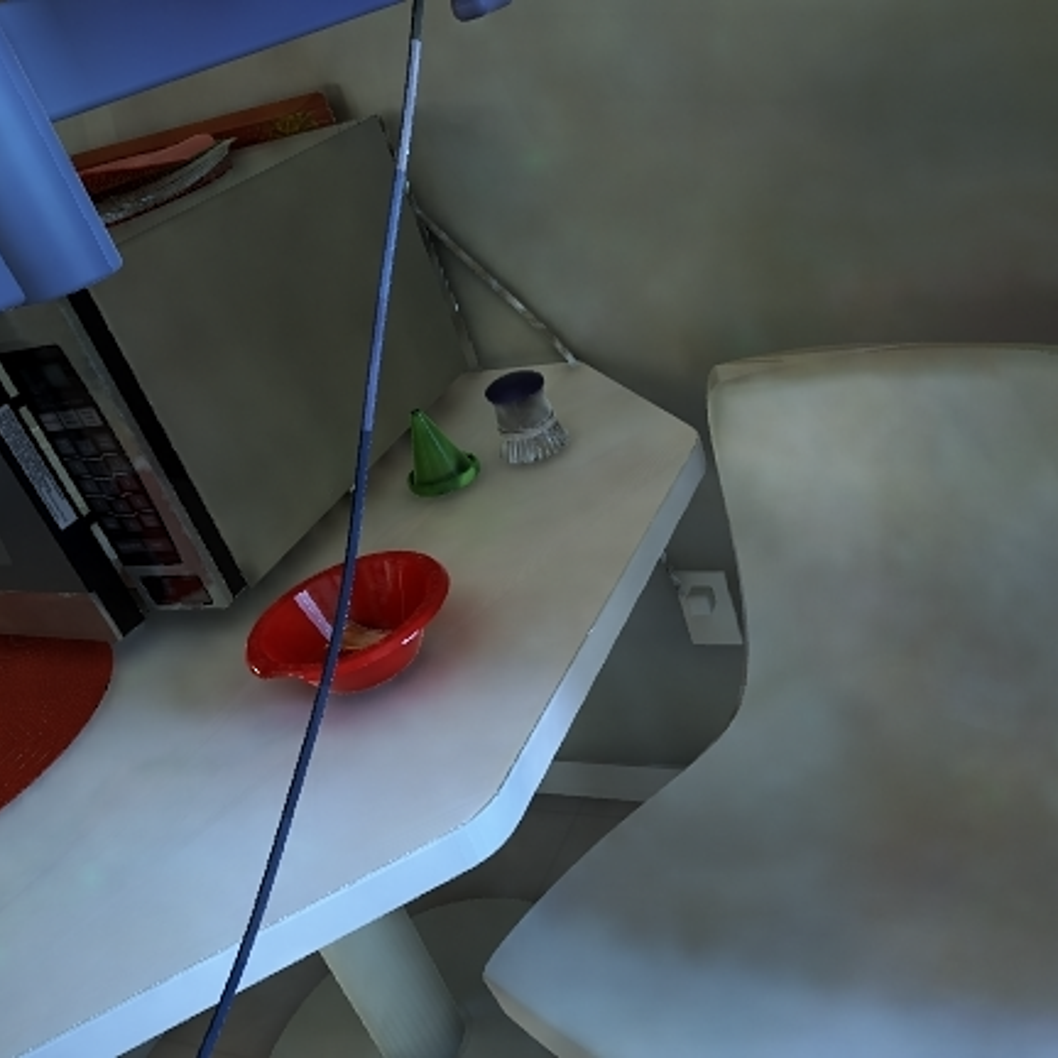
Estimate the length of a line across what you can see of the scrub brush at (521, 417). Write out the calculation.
Actual size ≈ 8.8 cm
Endpoints: (503, 374), (540, 460)
Size in the image = sqrt((540 - 503)^2 + (460 - 374)^2) = 94 px
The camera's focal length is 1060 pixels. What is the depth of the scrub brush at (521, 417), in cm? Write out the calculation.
Depth = focal length * actual size / size in the image = 1060 * 8.8 / 94 = 99.2 cm
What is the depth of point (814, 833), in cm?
90.8
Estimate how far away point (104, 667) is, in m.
0.868
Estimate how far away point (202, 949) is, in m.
0.575
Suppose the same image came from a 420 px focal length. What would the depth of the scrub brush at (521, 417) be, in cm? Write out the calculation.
Depth = focal length * actual size / size in the image = 420 * 8.8 / 94 = 39.3 cm
